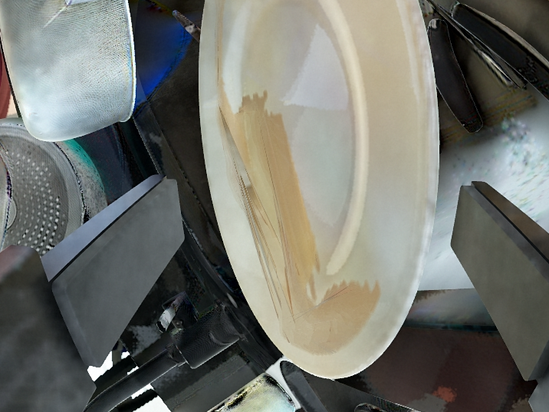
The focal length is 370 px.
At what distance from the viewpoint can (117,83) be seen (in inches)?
10.04

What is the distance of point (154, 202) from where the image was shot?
0.078 metres

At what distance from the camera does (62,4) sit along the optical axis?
0.195m

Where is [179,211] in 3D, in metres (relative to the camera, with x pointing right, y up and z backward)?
(-0.025, -0.001, -0.093)

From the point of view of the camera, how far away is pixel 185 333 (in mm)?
349

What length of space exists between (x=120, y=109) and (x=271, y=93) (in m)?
0.153

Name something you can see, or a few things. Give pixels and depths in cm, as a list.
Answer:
- cream plate (349, 167): 14.4 cm
- dark-handled utensil (440, 44): 19.7 cm
- black-handled knife (524, 61): 15.4 cm

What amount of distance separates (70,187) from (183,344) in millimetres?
199

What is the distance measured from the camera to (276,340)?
21.6 cm

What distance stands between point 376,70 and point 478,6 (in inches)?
5.69

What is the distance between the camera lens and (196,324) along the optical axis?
0.357 m

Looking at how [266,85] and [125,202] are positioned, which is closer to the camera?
[125,202]

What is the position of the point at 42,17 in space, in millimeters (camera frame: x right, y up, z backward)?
(-161, 125, -191)

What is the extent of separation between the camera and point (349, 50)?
11.9cm

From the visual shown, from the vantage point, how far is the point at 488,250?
64 millimetres

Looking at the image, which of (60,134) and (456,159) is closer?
(456,159)

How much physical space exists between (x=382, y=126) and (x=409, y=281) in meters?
0.044

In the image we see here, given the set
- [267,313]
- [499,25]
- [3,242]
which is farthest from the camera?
[3,242]
